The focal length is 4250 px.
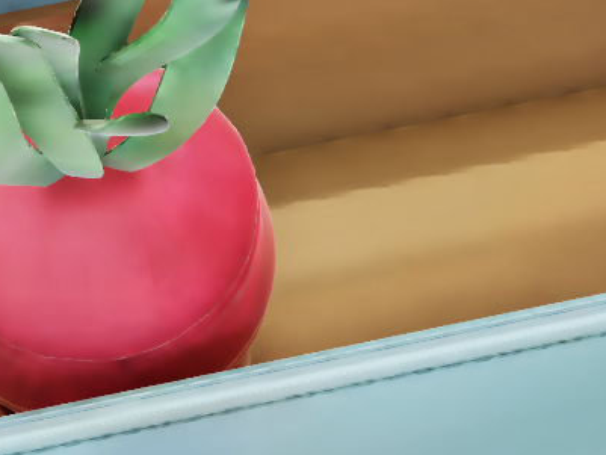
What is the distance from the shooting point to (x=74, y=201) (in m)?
0.584

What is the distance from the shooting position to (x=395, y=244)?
654mm

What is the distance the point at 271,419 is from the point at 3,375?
4.0 cm

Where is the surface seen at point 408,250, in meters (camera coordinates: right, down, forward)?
(0.016, 0.003, 0.654)

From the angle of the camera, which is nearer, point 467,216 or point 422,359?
point 422,359

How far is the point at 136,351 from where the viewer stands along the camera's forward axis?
591mm

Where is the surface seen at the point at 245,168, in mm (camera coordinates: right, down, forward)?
(-8, -8, 599)

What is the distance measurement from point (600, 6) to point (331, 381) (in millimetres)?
103

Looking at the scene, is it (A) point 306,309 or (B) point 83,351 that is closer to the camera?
(B) point 83,351

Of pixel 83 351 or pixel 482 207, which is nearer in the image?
pixel 83 351

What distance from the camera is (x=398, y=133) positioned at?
66.7 centimetres

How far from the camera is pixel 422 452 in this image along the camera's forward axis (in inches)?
23.90

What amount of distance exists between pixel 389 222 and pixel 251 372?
0.094 m

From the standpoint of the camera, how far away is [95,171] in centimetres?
57.7

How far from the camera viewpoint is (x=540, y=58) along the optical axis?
664mm

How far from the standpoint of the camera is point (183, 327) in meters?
0.592
